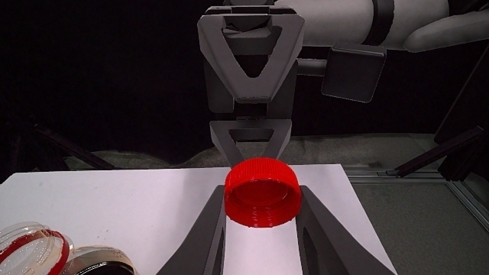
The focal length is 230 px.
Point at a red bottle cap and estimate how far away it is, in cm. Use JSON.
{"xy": [256, 187], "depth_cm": 9.5}
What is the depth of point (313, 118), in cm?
136.4
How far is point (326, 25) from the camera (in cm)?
27.7
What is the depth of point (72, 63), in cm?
101.9
